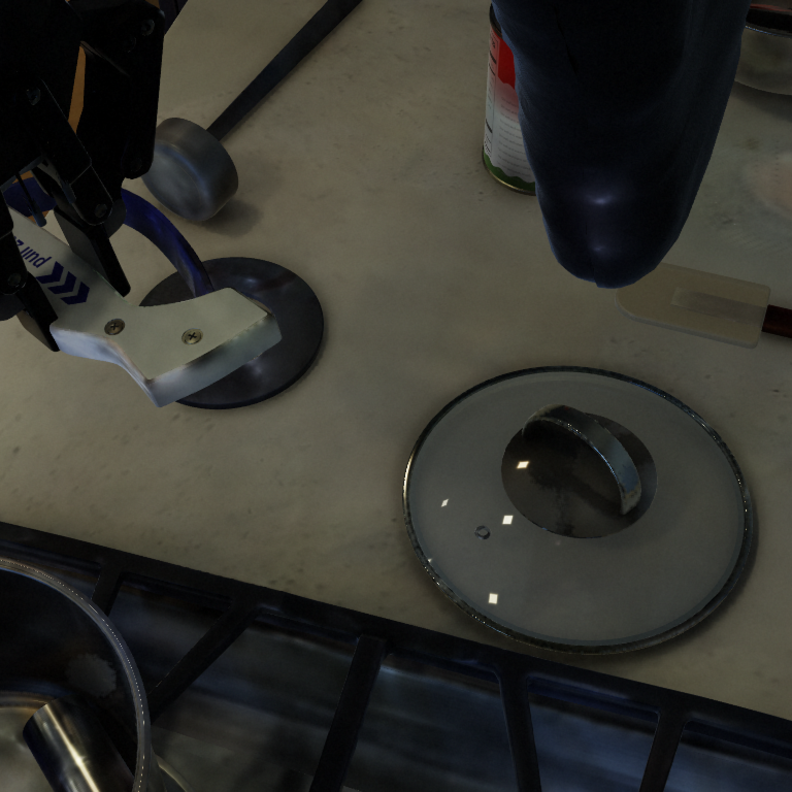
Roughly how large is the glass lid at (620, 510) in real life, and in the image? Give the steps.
True size ≈ 17.6 cm
Edge pixels: (402, 510), (751, 510)
Size in the image = 751 - 402 = 349 px
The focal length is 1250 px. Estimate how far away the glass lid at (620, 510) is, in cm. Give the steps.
Distance from the camera = focal length * true size / size in the image = 1250 * 17.6 / 349 = 63.0 cm
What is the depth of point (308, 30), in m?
0.91
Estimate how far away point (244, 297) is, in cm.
42.6
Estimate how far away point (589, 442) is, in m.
0.60
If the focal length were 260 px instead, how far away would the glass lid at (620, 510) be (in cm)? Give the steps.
Distance from the camera = focal length * true size / size in the image = 260 * 17.6 / 349 = 13.1 cm
